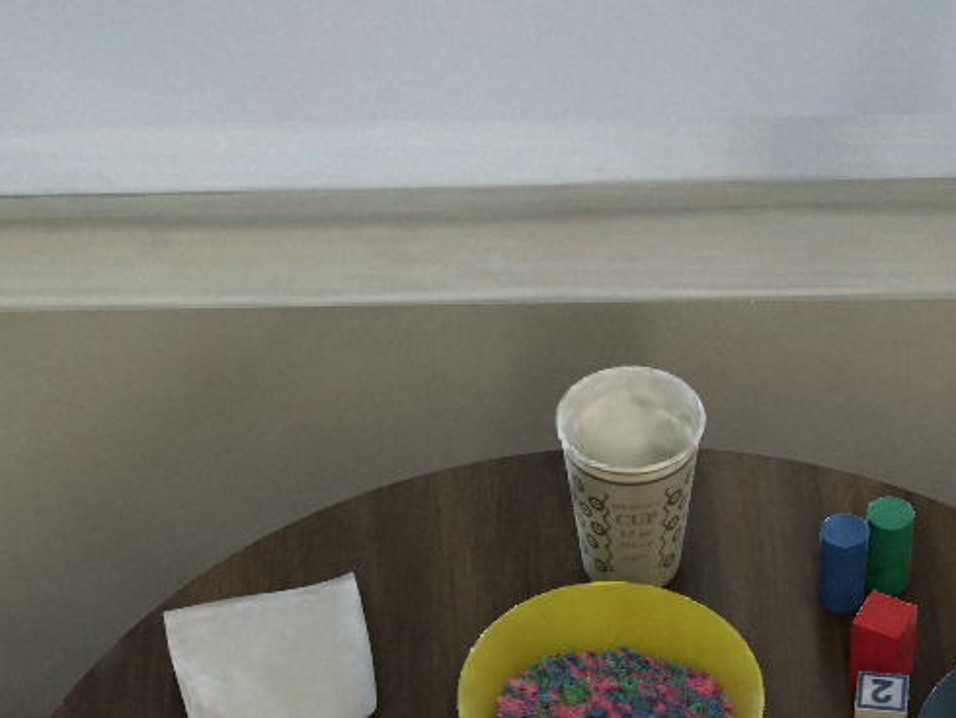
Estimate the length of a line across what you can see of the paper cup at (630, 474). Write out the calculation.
Physical span ≈ 7.5 cm
Opposite edges: (567, 468), (692, 480)
Span in pixels = √((692 − 567)² + (480 − 468)²) = 126 px
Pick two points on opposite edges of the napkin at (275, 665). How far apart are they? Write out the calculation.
Physical span ≈ 11.7 cm
Opposite edges: (179, 686), (370, 646)
Span in pixels = √((370 − 179)² + (686 − 646)²) = 195 px
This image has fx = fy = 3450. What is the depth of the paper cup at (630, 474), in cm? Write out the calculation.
Distance = focal length × physical span ÷ span in pixels = 3450 × 7.5 ÷ 126 = 205.4 cm
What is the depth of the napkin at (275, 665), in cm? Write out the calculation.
Distance = focal length × physical span ÷ span in pixels = 3450 × 11.7 ÷ 195 = 207.0 cm
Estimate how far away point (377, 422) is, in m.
2.68
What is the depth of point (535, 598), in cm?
203.2
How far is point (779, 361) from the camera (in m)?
2.63
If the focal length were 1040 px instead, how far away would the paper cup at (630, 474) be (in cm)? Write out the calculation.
Distance = focal length × physical span ÷ span in pixels = 1040 × 7.5 ÷ 126 = 61.9 cm
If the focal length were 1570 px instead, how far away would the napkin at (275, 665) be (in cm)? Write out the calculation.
Distance = focal length × physical span ÷ span in pixels = 1570 × 11.7 ÷ 195 = 94.2 cm
